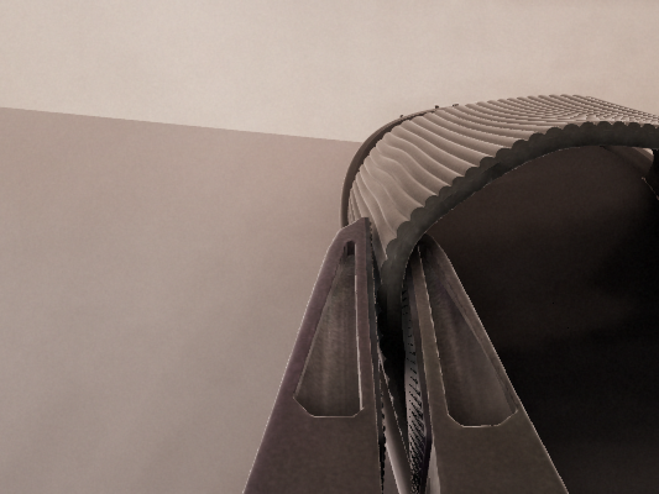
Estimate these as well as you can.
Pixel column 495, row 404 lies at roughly 0.079 m from the camera.
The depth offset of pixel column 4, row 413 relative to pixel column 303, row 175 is -0.094 m.
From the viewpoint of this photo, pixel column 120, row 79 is 0.308 m away.
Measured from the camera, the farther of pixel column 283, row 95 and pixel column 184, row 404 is pixel column 283, row 95.
